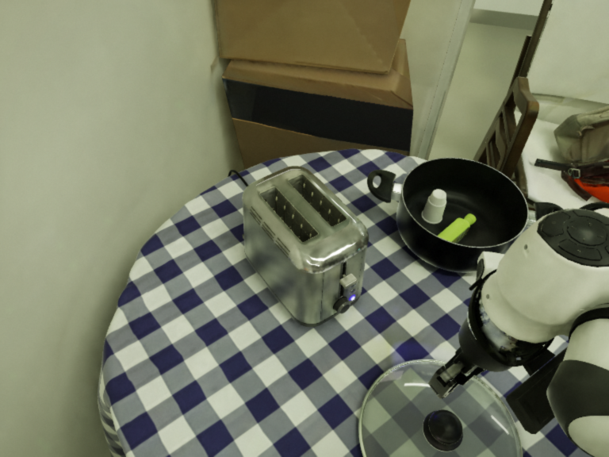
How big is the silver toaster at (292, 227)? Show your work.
True size ~ 28.0 cm
Edges: (255, 181), (353, 303)
Apparent size = sqrt((353 - 255)**2 + (303 - 181)**2) = 156 px
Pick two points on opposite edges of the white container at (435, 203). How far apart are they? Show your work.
True size ~ 7.7 cm
Edges: (429, 222), (440, 189)
Apparent size = sqrt((440 - 429)**2 + (222 - 189)**2) = 35 px
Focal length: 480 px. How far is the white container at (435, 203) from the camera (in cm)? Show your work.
Depth = focal length * true size / apparent size = 480 * 7.7 / 35 = 105.6 cm
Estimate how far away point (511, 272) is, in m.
0.449
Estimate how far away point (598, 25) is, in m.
1.438
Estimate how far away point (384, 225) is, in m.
1.022
